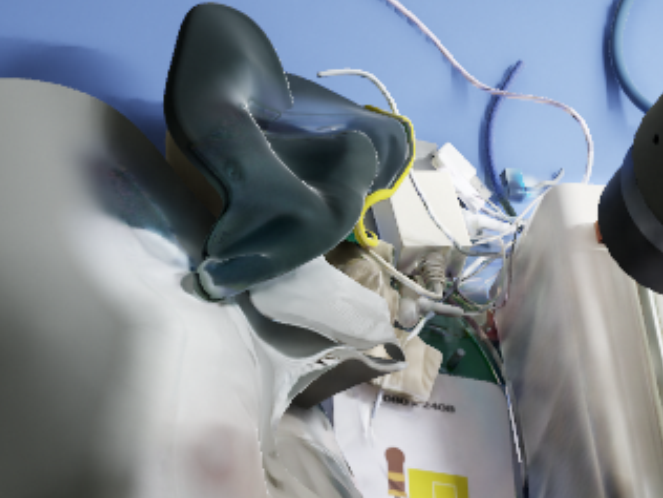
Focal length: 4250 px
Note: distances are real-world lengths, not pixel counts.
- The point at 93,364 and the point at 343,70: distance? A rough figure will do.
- 0.3 meters.
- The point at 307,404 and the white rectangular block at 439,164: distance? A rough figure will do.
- 0.2 meters.
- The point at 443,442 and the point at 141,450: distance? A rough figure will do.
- 0.2 meters.
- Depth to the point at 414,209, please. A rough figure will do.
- 2.0 meters.
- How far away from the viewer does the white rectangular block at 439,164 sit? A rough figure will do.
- 2.1 meters.
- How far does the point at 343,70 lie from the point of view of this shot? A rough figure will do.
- 2.0 meters.
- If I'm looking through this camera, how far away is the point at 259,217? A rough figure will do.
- 1.9 meters.
